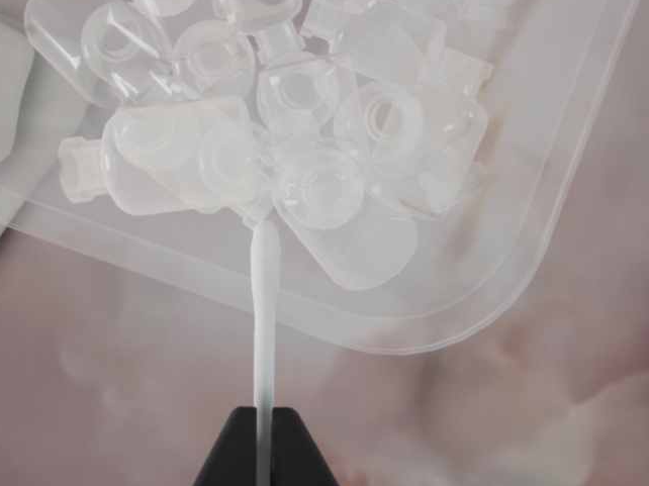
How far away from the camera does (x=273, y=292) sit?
0.342 ft

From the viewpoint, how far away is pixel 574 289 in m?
0.225

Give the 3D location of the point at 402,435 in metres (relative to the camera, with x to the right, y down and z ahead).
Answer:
(0.022, 0.056, 0.224)

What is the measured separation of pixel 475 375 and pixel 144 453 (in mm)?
98

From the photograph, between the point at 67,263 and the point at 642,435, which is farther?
the point at 642,435

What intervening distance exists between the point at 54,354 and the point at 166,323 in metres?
0.033

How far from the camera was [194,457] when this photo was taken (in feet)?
0.716

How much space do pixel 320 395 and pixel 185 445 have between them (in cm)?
4.2

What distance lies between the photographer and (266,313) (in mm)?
104

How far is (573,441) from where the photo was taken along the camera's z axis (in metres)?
0.229

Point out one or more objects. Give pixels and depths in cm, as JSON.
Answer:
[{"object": "empty vial", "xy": [181, 164], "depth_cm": 13.2}]

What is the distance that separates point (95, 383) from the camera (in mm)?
214

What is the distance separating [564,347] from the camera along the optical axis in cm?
22.6

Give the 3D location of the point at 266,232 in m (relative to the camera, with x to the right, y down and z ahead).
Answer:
(-0.008, -0.001, 0.103)

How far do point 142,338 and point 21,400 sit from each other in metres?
0.039

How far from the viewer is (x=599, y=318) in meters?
0.226
